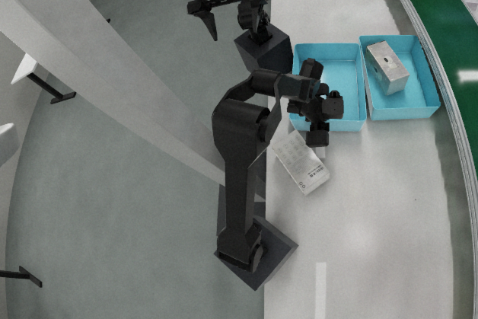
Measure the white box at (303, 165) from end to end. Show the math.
True size ≈ 17.6 cm
Endpoints: (284, 137), (318, 185)
Size in pixels = sqrt((318 - 284)^2 + (185 - 137)^2) = 59 px
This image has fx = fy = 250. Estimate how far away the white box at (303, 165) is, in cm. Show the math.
Distance = focal length * true size / size in pixels = 250 * 17.6 / 59 = 74.6 cm
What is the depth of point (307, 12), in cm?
107.3
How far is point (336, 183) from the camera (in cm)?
76.0
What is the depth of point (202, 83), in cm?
202.6
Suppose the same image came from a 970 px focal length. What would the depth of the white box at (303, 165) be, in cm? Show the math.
Distance = focal length * true size / size in pixels = 970 * 17.6 / 59 = 289.4 cm
